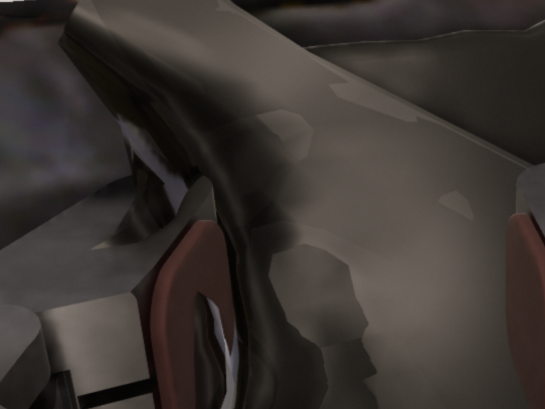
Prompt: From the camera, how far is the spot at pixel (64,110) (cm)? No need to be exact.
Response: about 20cm

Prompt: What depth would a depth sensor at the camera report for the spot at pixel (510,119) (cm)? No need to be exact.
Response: about 20cm

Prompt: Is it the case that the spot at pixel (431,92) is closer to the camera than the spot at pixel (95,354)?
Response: no

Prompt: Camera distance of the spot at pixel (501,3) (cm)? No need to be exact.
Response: about 21cm

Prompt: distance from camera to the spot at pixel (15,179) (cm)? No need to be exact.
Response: about 20cm

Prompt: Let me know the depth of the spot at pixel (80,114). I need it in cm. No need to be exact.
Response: about 20cm

